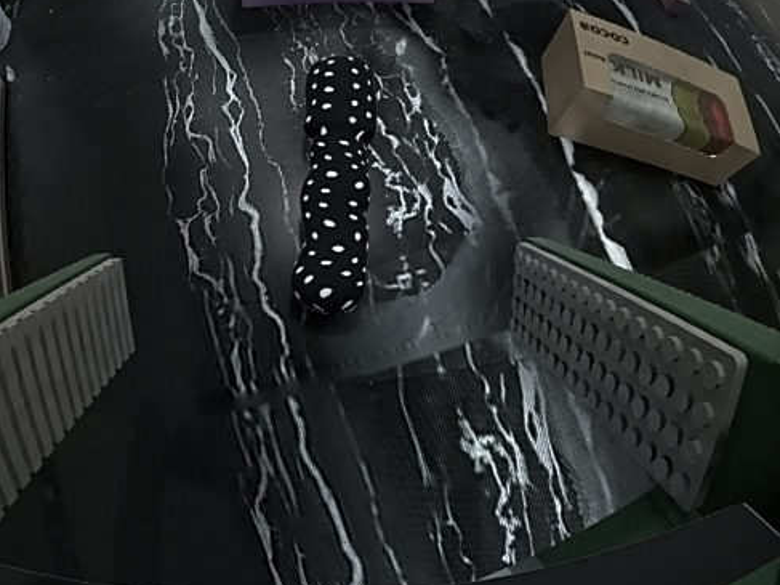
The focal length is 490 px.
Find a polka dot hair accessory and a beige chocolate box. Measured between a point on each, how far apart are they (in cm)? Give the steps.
Polka dot hair accessory: at (340, 220), depth ≈ 15.4 cm
Beige chocolate box: at (683, 108), depth ≈ 16.5 cm
Gap across the image ≈ 15.1 cm
Depth gap = 16.5 - 15.4 = 1.1 cm
Total distance = √(gap across the image² + depth gap²) = √(15.1² + 1.1²) = 15.1 cm
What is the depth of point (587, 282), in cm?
7.5
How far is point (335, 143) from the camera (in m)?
0.16
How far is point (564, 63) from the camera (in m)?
0.18
